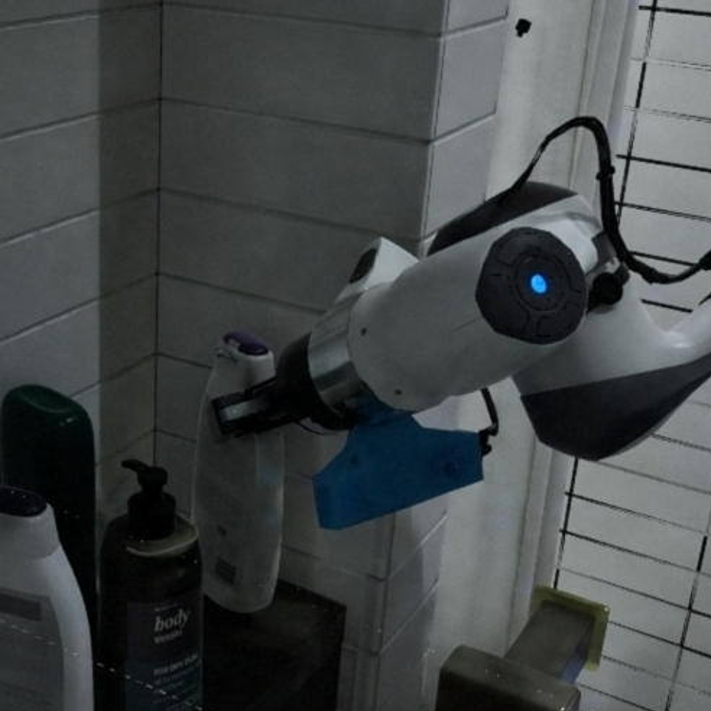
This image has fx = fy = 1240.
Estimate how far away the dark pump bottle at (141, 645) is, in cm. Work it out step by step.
True size ≈ 7.0 cm
Edges: (98, 645), (201, 645)
Size in the image = 201 - 98 = 103 px
Distance = focal length · true size / size in the image = 1240 · 7.0 / 103 = 84.3 cm
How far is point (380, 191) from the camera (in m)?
0.924
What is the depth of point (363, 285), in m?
0.816
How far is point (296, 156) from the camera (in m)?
0.952
